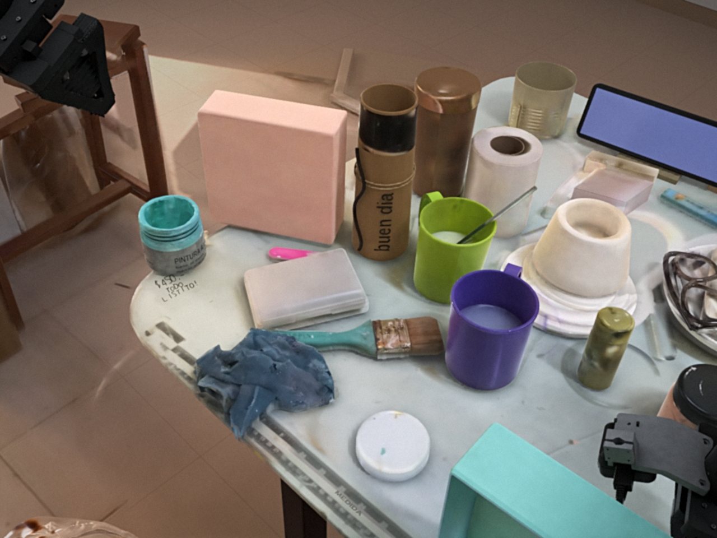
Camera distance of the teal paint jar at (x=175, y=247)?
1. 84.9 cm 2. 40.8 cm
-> 1. 84.9 cm
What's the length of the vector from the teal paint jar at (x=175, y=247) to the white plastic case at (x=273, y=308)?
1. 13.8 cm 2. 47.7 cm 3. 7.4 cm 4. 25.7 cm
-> 1. 13.8 cm
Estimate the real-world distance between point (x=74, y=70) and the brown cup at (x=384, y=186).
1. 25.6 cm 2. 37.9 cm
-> 2. 37.9 cm
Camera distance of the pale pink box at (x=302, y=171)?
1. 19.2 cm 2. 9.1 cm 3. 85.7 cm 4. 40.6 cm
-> 3. 85.7 cm
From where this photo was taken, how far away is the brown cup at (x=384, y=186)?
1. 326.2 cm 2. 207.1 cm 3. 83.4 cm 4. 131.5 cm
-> 3. 83.4 cm
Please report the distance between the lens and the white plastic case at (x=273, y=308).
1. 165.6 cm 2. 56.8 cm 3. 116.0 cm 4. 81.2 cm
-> 4. 81.2 cm
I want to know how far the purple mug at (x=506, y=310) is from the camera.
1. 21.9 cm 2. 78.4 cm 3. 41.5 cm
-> 2. 78.4 cm
